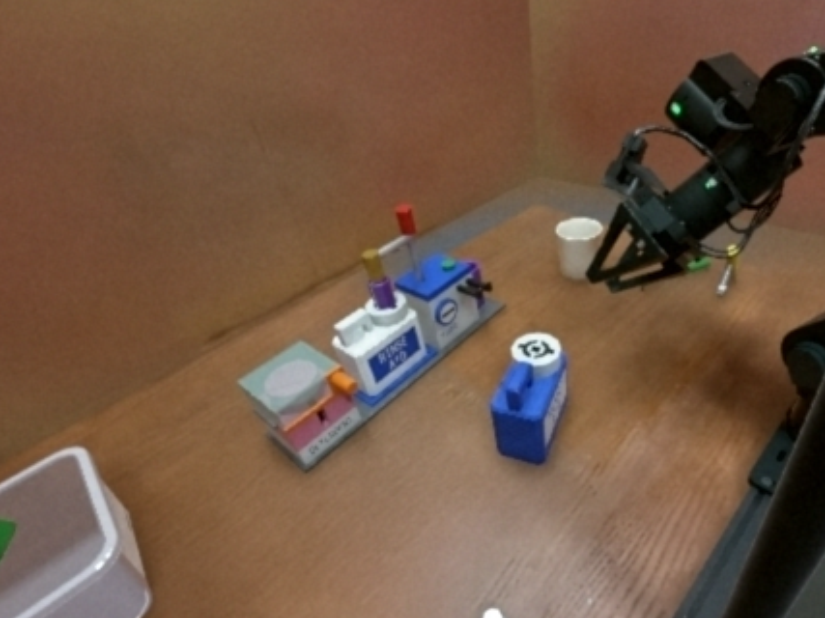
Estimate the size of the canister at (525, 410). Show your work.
Real span ≈ 14.4 cm
Edges: (509, 457), (552, 338)
Apparent span = √((552 − 509)² + (457 − 338)²) = 127 px
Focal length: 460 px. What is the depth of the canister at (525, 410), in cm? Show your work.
Depth = focal length × real span ÷ apparent span = 460 × 14.4 ÷ 127 = 52.2 cm
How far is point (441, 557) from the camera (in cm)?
44.7
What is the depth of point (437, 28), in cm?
84.6
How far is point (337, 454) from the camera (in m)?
0.56
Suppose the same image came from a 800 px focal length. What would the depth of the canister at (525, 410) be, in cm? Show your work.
Depth = focal length × real span ÷ apparent span = 800 × 14.4 ÷ 127 = 90.7 cm
